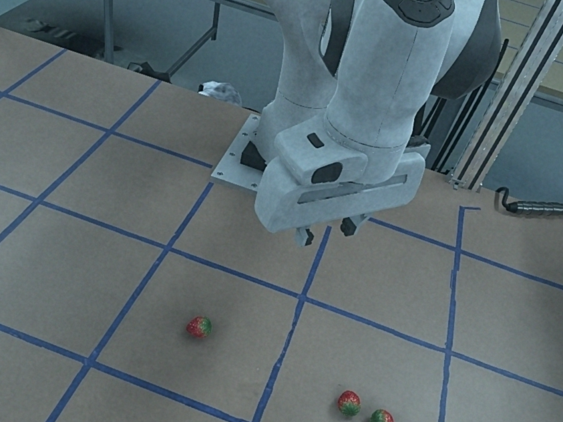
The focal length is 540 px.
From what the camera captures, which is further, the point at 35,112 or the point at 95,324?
the point at 35,112

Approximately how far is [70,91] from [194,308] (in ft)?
2.057

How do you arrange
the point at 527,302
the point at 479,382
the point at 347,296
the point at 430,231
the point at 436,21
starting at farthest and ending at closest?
the point at 430,231, the point at 527,302, the point at 347,296, the point at 479,382, the point at 436,21

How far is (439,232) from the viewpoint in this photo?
1.064m

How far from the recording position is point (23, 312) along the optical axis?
2.470ft

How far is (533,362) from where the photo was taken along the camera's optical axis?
0.868 meters

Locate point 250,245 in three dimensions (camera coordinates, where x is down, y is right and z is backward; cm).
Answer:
(6.1, -5.5, -93.8)

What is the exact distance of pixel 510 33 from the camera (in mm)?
1932

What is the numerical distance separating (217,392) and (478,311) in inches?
18.92

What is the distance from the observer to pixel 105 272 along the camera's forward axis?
32.82 inches

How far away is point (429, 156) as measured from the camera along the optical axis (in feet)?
6.161

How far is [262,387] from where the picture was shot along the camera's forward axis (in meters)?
0.739

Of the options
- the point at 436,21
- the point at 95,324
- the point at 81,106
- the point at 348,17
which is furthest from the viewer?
the point at 81,106

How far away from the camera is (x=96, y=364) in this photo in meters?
0.715

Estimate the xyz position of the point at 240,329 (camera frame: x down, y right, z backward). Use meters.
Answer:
(0.179, -0.061, -0.804)

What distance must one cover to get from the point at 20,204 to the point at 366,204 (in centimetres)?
60.7

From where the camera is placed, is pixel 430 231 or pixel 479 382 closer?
pixel 479 382

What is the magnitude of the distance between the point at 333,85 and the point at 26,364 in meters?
0.650

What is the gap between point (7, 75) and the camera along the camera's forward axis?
116.9 cm

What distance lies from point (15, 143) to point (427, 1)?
0.832 m

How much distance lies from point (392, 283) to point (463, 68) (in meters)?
0.468

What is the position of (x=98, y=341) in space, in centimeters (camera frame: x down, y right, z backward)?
(18.4, -25.7, -74.2)

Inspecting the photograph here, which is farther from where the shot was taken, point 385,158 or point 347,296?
point 347,296
